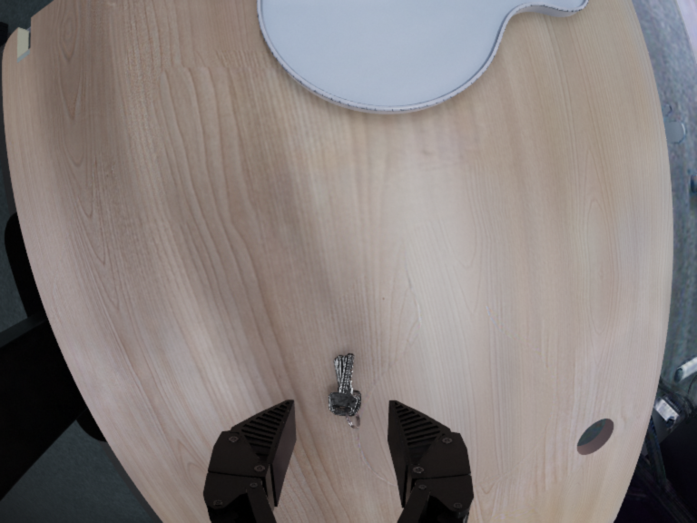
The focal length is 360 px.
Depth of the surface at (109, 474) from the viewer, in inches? 42.5 in.
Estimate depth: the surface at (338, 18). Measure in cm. 20.0 cm.
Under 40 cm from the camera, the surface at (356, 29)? Yep.
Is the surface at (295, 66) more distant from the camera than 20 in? Nope.
